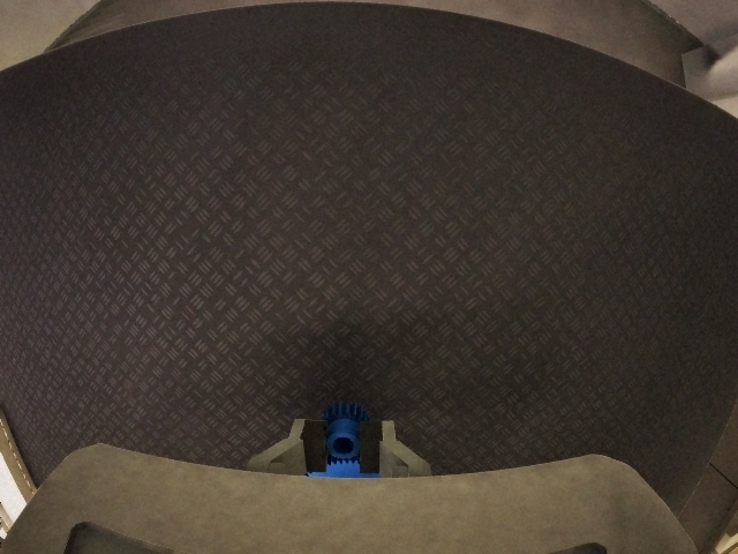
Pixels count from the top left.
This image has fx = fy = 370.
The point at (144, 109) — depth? 148 mm
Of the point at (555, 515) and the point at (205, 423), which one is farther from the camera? the point at (205, 423)
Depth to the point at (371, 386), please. 177 mm
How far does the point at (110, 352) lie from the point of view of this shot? 174 mm
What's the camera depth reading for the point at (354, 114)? 151 mm
